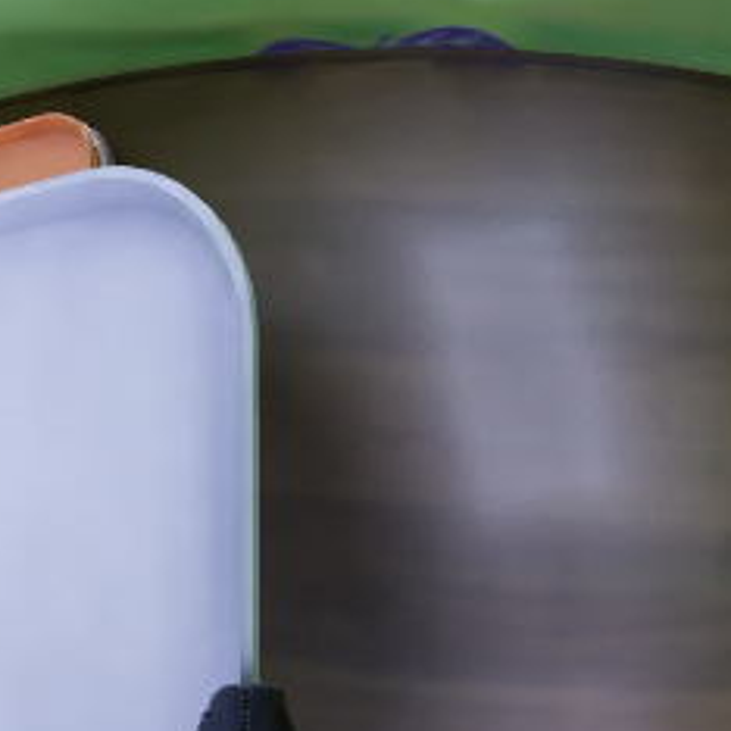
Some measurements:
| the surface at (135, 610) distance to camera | 4.0 inches |
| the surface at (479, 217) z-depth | 10.6 inches |
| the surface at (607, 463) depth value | 10.1 inches |
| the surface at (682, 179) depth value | 10.2 inches |
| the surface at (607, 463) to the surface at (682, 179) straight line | 5.1 inches |
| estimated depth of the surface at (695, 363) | 10.0 inches |
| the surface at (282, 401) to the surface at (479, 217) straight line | 4.6 inches |
